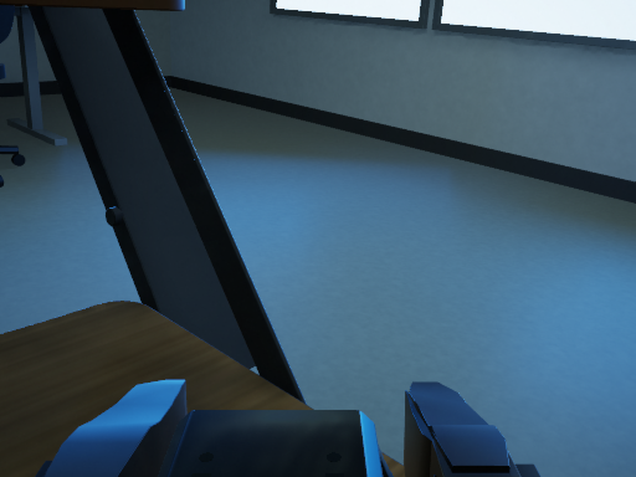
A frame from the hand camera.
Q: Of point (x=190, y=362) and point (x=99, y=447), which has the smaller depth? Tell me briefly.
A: Point (x=99, y=447), it seems.
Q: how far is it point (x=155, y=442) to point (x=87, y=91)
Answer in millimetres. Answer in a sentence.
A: It's about 178 millimetres.
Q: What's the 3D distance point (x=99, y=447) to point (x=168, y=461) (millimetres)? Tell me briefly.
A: Looks like 44 millimetres.
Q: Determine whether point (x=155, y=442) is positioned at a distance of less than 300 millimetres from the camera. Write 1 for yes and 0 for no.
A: 1
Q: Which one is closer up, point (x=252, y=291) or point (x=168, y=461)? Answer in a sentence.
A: Pretty sure it's point (x=168, y=461).
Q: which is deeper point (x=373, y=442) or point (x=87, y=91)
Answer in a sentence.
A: Point (x=87, y=91) is deeper.
